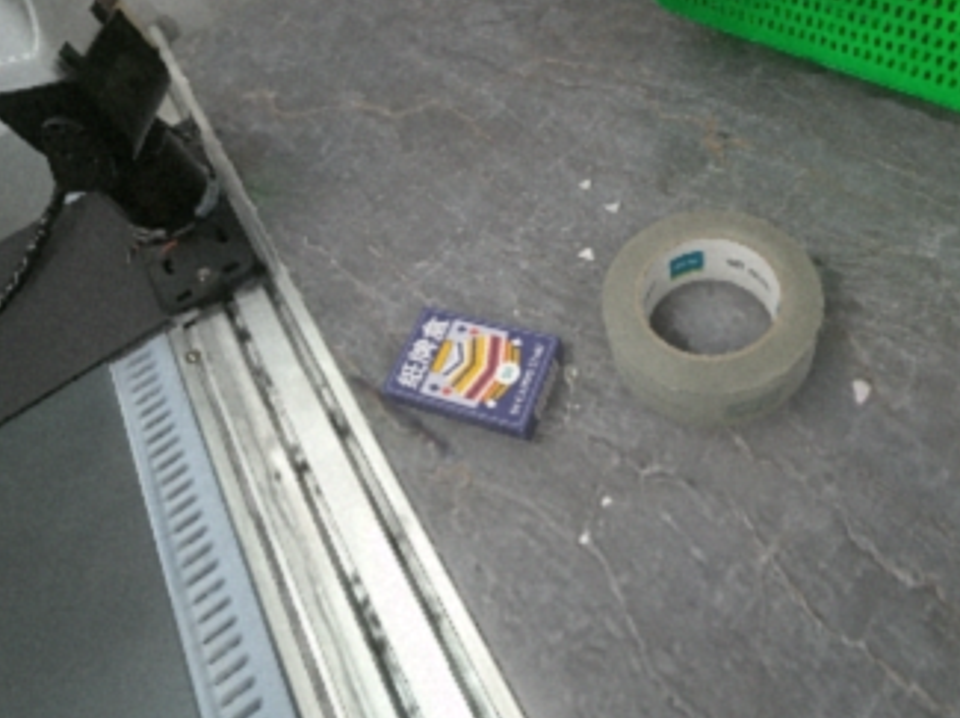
I'd like to know the width of the clear tape roll. Answer in m. Number only.
0.111
How far is the clear tape roll from where the picture was taken, in m? Number only.
0.368
